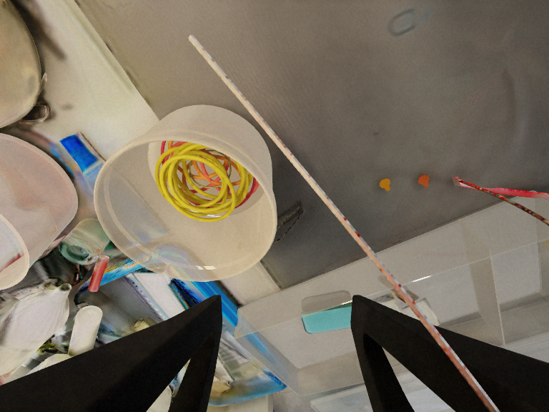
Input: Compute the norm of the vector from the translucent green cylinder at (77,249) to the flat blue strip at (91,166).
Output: 5 cm
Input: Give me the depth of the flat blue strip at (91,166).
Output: That's 14 cm.
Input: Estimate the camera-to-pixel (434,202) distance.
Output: It's about 16 cm away.
